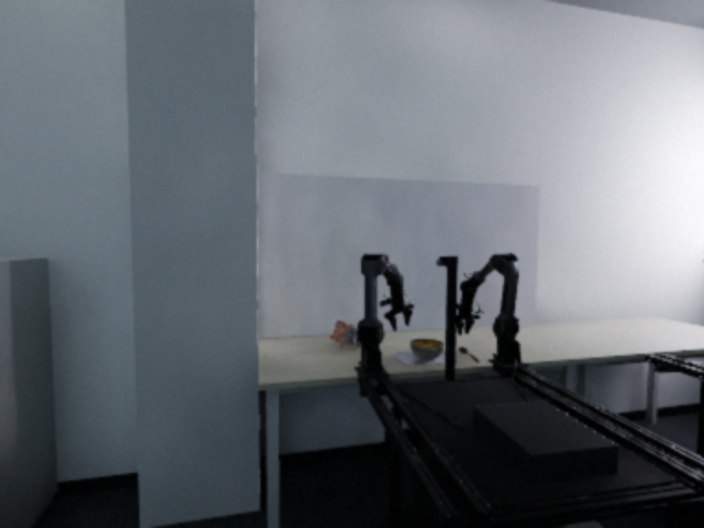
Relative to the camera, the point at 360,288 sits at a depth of 7.3 feet.
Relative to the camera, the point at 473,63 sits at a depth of 7.6 feet.
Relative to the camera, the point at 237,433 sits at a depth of 5.8 feet.
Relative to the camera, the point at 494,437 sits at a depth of 3.2 feet.
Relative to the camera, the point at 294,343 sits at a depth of 6.6 feet.
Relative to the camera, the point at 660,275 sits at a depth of 9.0 feet.
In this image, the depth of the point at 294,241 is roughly 7.0 feet.
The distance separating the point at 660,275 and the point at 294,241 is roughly 8.6 feet.
